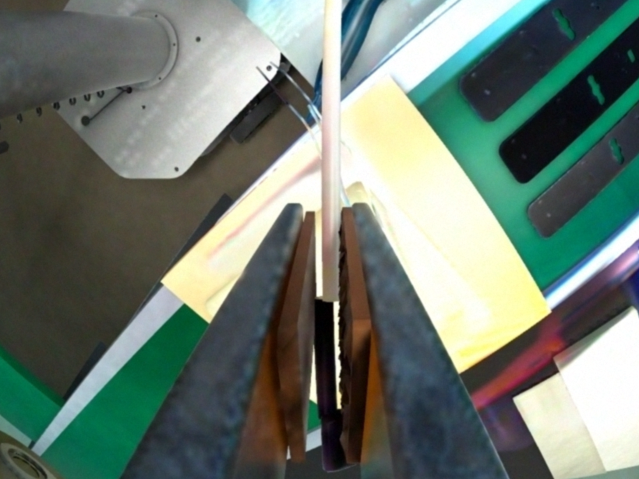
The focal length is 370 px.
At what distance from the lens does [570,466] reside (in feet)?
2.938

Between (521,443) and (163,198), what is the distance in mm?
1456

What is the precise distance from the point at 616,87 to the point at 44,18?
0.819m

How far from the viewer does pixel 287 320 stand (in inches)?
1.62

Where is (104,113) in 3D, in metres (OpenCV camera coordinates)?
(-0.559, -0.324, 0.824)

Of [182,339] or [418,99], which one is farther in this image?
[182,339]

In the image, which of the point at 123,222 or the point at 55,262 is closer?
the point at 123,222

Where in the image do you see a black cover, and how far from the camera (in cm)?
(496, 92), 41.4 cm

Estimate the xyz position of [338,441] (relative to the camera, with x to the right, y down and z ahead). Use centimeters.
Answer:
(0.4, 4.7, 7.8)

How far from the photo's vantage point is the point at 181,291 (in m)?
0.530

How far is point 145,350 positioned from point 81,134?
615 millimetres

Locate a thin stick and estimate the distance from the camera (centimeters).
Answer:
[323, 303], 7.9 centimeters

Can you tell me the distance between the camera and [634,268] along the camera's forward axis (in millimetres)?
549

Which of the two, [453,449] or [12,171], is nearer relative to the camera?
[453,449]

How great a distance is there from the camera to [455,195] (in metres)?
0.450

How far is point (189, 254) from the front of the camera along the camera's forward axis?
501 mm

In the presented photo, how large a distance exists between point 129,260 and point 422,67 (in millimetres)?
1476

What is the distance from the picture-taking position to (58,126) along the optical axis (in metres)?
1.218

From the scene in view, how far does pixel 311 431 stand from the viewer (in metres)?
0.748
